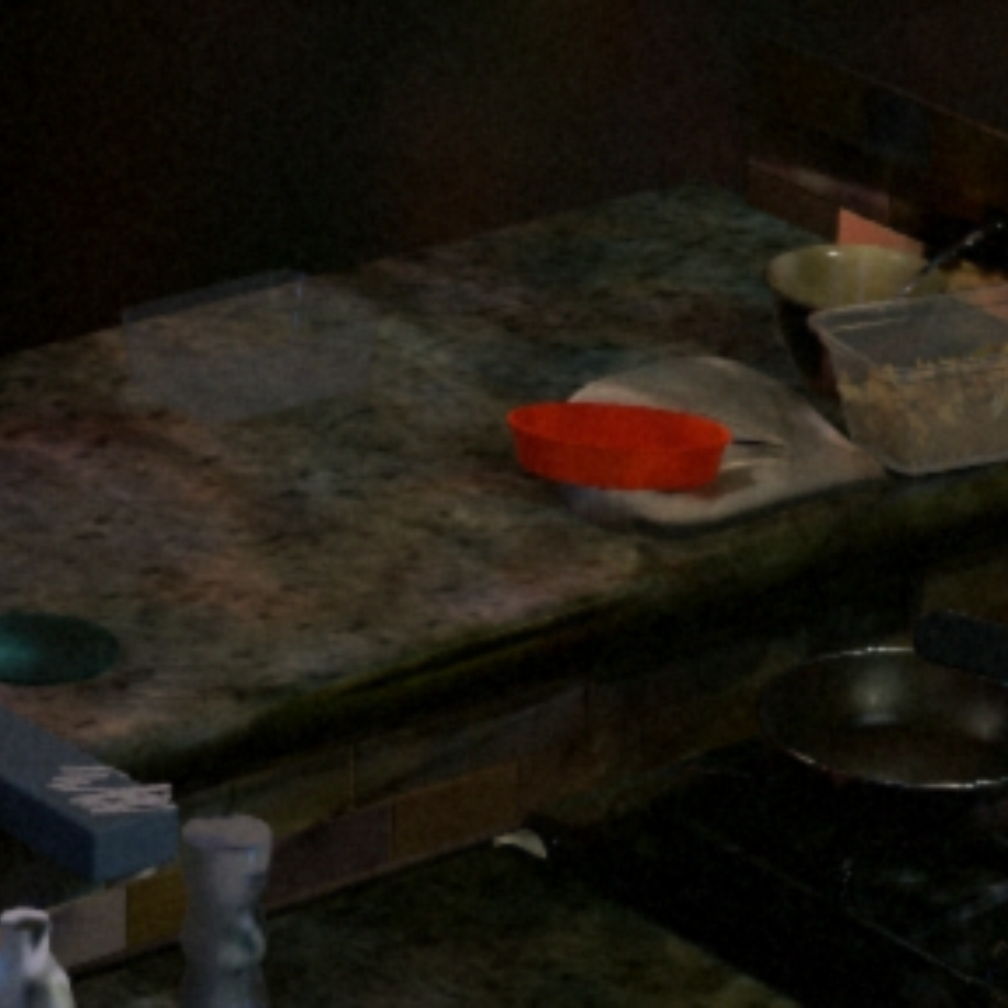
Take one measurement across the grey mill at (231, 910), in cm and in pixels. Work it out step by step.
Real span ~ 4.3 cm
Edges: (186, 909), (262, 911)
Span in the image = sqrt((262 - 186)**2 + (911 - 909)**2) = 76 px
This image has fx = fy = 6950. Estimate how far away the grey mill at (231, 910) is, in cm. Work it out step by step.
Depth = focal length * real span / span in the image = 6950 * 4.3 / 76 = 393.2 cm
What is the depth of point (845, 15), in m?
4.85
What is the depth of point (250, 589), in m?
4.29
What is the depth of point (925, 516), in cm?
448.3
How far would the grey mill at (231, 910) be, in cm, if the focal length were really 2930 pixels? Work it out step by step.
Depth = focal length * real span / span in the image = 2930 * 4.3 / 76 = 165.8 cm
